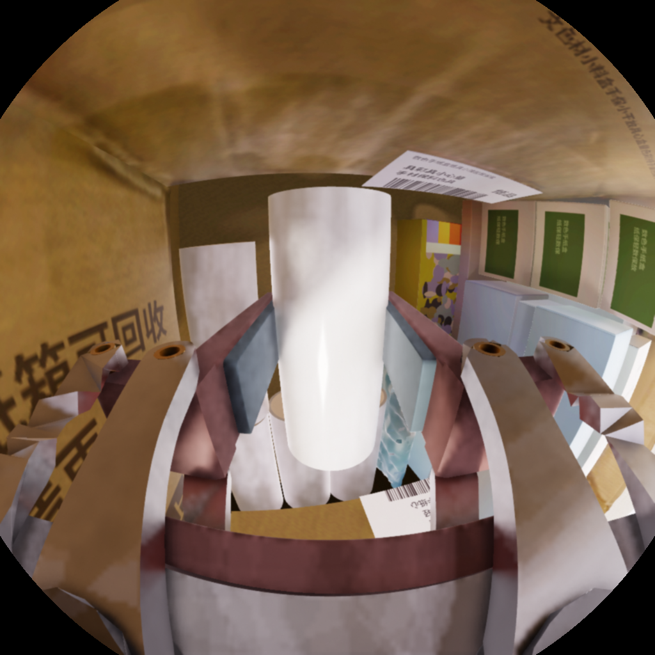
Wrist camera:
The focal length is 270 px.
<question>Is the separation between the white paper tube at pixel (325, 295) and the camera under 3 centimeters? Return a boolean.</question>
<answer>false</answer>
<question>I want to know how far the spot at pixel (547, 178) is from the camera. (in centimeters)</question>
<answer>6.8 centimeters</answer>
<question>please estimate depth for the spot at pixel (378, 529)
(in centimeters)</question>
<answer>13.0 centimeters</answer>
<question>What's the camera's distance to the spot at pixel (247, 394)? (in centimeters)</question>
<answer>5.6 centimeters</answer>
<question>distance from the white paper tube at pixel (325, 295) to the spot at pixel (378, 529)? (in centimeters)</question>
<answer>14.9 centimeters</answer>
